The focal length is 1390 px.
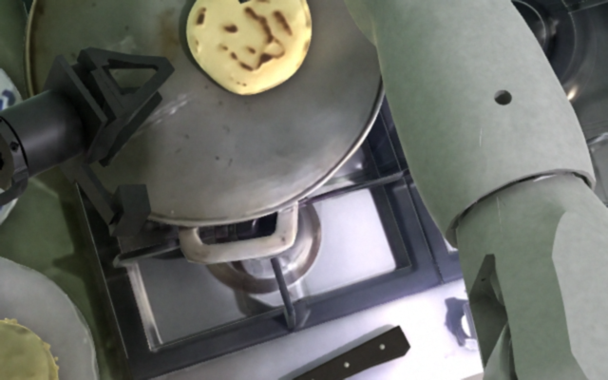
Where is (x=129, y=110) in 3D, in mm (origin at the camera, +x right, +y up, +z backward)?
(-136, 62, -1087)

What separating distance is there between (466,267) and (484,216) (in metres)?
0.04

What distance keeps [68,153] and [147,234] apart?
161 millimetres

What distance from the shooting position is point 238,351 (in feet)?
3.93

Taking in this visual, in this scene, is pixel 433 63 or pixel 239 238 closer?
pixel 433 63

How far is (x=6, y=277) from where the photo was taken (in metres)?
1.20

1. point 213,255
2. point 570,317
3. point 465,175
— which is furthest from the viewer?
point 213,255

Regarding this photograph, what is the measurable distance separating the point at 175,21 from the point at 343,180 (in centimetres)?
20.4

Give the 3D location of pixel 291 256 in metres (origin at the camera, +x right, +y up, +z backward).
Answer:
(-0.011, -0.057, -1.203)

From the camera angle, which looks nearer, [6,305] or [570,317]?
[570,317]

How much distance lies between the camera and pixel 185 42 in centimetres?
122.1

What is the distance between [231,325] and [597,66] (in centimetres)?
40.5

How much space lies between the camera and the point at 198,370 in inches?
47.05

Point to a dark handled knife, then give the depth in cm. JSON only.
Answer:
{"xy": [391, 339], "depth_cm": 118.5}

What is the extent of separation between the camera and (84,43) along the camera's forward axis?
1.22m

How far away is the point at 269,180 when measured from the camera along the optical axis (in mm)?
1193

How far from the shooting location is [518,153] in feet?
2.61

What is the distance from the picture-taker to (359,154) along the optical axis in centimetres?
124.5
